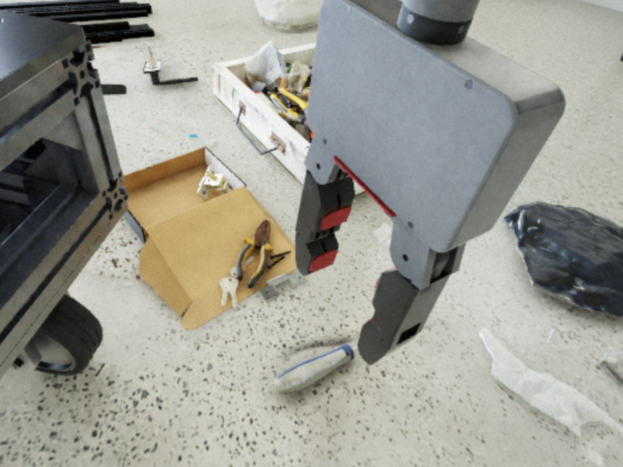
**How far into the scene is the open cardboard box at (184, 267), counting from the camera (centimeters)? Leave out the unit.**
65.2

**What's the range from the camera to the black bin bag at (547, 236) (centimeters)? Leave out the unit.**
76.9

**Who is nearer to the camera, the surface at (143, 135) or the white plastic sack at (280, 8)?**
surface at (143, 135)

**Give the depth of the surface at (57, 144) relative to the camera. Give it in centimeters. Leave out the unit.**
34.4

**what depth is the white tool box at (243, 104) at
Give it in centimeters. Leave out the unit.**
92.2

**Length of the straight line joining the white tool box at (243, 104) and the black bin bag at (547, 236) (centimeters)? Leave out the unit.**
66.1

